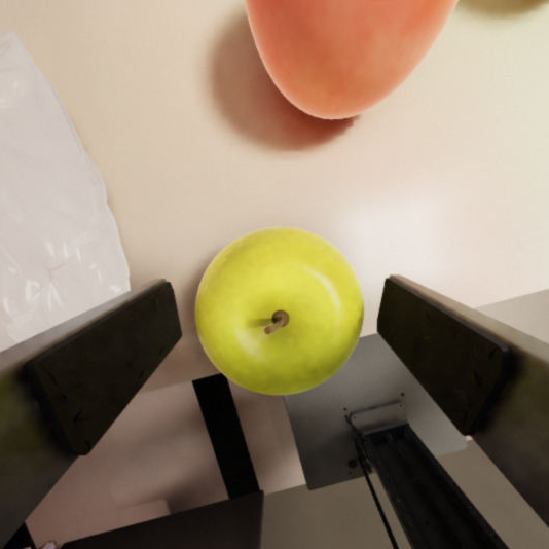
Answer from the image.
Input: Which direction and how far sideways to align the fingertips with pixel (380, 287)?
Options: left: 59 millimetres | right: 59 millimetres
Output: right: 59 millimetres
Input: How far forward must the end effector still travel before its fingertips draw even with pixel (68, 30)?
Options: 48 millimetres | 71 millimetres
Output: 71 millimetres
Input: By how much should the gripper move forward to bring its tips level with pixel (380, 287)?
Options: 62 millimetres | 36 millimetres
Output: 36 millimetres
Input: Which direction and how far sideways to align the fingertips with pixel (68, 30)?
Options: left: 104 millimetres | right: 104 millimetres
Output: left: 104 millimetres
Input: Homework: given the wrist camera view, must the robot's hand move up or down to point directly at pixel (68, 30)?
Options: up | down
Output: up
